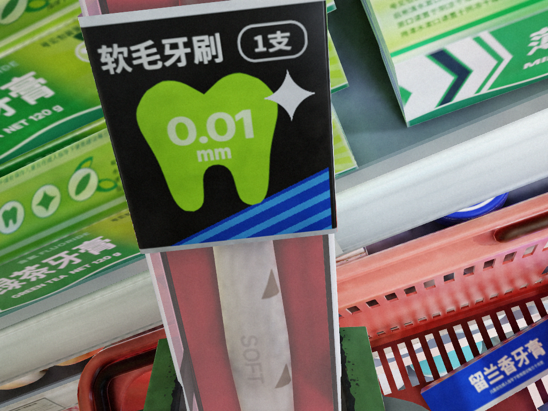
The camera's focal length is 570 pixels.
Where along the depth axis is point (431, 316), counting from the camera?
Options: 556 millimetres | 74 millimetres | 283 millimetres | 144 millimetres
556 millimetres
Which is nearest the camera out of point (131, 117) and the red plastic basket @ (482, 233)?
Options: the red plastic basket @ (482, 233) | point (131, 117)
point (131, 117)
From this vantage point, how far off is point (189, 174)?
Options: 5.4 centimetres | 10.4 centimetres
10.4 centimetres
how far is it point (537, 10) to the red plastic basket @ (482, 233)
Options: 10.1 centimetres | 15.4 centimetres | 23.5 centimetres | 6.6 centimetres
23.5 centimetres
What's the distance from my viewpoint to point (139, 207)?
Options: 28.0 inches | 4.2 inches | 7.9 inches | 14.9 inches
4.2 inches
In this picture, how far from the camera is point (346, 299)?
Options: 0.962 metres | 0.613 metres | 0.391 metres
0.391 metres
